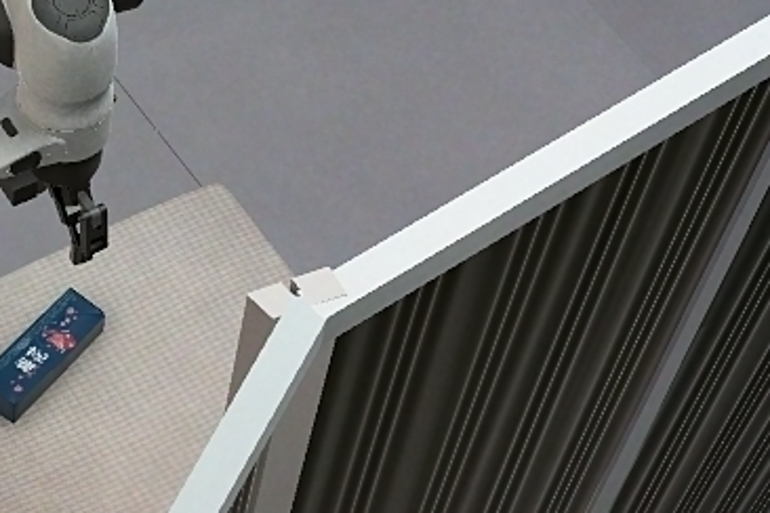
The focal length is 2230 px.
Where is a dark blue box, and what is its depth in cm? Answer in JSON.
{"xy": [22, 377], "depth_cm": 243.8}
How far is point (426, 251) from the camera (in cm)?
133.0
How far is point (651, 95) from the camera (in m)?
1.412
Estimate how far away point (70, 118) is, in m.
2.009
